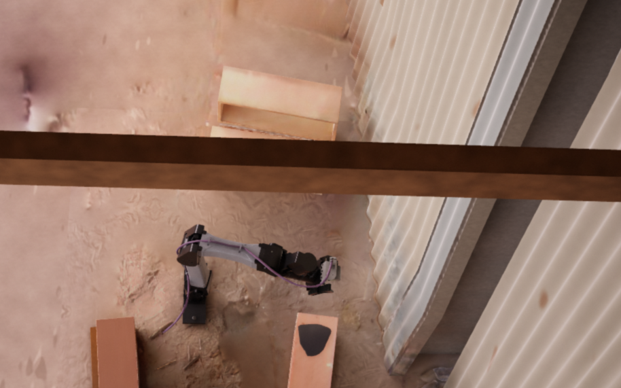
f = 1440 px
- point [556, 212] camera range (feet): 10.0
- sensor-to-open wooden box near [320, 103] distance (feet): 15.4
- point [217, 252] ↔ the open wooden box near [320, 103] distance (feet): 2.3
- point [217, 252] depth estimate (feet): 13.9
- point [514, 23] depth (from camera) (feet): 9.5
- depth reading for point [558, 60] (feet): 9.1
